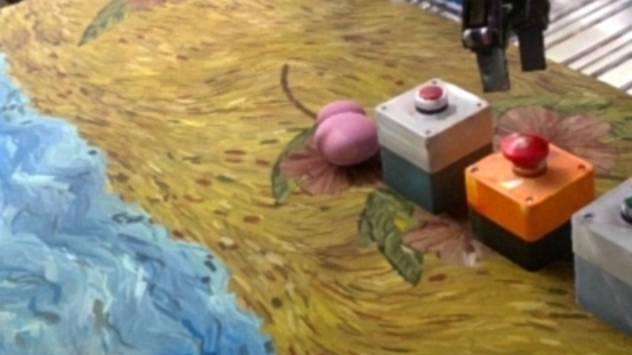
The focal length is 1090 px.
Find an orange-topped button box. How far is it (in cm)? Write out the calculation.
Position in the image: (516, 178)
Endpoints: (495, 250), (555, 145)
Size in pixels = √((555 − 495)² + (250 − 145)²) = 121 px
Actual size ≈ 9.8 cm
Depth = focal length × actual size / size in pixels = 1090 × 9.8 / 121 = 88.3 cm
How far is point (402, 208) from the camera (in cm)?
95.3
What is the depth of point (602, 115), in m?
1.046
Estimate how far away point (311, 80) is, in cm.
117.6
